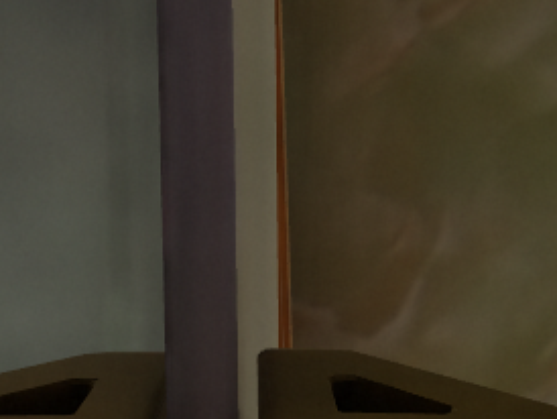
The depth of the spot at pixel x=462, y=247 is 0.219 metres.
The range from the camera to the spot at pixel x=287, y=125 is 0.221 metres.
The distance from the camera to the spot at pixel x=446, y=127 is 0.217 metres.
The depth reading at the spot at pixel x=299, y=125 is 0.221 metres.
